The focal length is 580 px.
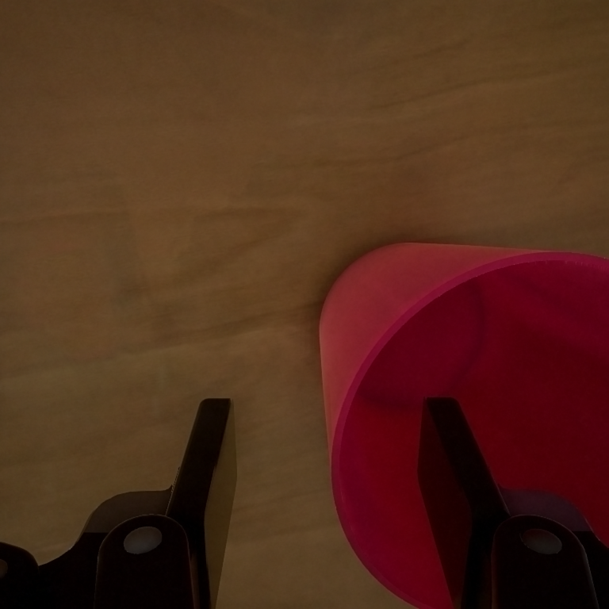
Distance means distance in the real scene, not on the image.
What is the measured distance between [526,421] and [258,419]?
0.275ft

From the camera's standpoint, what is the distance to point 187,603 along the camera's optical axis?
0.07 meters

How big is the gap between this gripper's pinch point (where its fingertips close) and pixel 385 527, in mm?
26

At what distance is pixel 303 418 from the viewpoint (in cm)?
19.6

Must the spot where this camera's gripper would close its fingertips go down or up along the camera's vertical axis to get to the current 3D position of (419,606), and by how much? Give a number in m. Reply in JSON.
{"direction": "down", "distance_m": 0.032}

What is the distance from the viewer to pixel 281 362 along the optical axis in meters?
0.19

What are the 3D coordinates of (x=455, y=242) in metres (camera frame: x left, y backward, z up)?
(-0.049, -0.188, 0.020)

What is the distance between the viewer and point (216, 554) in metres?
0.10

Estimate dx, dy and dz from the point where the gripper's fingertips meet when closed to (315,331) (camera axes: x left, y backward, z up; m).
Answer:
(0.001, -0.063, 0.019)

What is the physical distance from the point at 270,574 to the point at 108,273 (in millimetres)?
121

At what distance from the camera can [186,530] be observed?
0.09m

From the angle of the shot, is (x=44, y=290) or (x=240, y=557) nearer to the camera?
(x=44, y=290)

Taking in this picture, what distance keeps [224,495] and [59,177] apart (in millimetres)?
109

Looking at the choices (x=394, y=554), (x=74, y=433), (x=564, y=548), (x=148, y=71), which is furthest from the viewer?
(x=74, y=433)

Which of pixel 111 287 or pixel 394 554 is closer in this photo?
pixel 394 554

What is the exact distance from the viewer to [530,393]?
0.17m

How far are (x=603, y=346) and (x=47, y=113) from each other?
15.9 cm

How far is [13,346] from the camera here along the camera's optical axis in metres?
0.18

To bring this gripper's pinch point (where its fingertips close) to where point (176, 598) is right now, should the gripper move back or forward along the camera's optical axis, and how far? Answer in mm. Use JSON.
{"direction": "back", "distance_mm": 57}

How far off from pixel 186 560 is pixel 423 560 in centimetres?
7.1

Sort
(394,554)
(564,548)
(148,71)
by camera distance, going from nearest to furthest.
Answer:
(564,548) → (394,554) → (148,71)

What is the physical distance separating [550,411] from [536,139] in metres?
0.09

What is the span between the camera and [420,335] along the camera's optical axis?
0.19 metres

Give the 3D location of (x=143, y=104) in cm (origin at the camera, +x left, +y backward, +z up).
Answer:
(4.6, -16.7, 5.7)

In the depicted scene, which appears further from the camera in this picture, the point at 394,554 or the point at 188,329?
the point at 188,329

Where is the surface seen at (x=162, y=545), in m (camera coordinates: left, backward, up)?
(0.019, -0.078, -0.032)

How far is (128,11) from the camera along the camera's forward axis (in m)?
0.16
